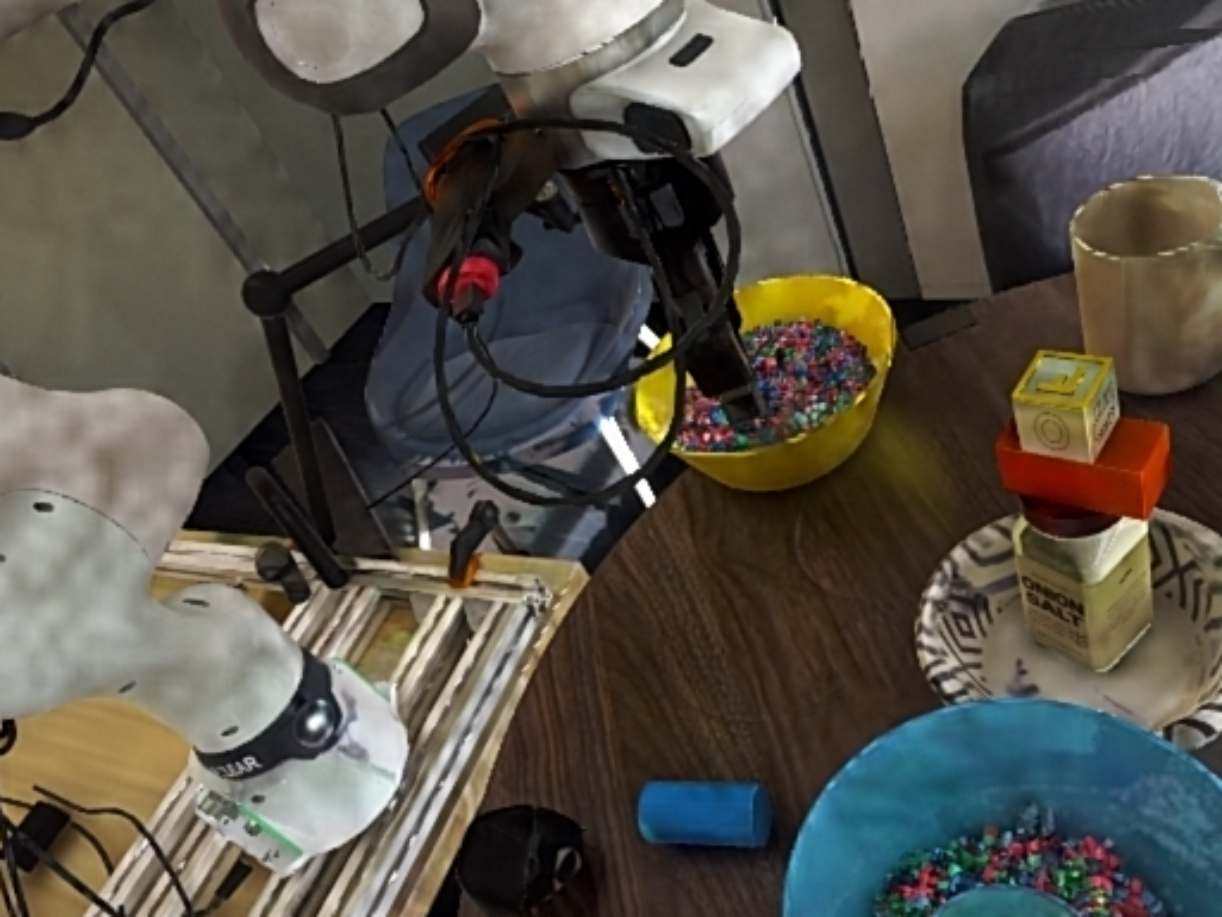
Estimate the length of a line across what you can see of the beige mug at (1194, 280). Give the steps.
Real size ≈ 11.6 cm
Edge pixels: (1180, 173), (1207, 380)
Apparent size = √((1207 - 1180)² + (380 - 173)²) = 209 px
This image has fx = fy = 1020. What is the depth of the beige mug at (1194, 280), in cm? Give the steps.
Distance from the camera = focal length × real size / apparent size = 1020 × 11.6 / 209 = 56.6 cm
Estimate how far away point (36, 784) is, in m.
1.166
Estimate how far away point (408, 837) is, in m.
0.890
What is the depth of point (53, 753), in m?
1.193
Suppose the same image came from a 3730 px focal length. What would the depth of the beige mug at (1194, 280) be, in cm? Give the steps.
Distance from the camera = focal length × real size / apparent size = 3730 × 11.6 / 209 = 207.0 cm
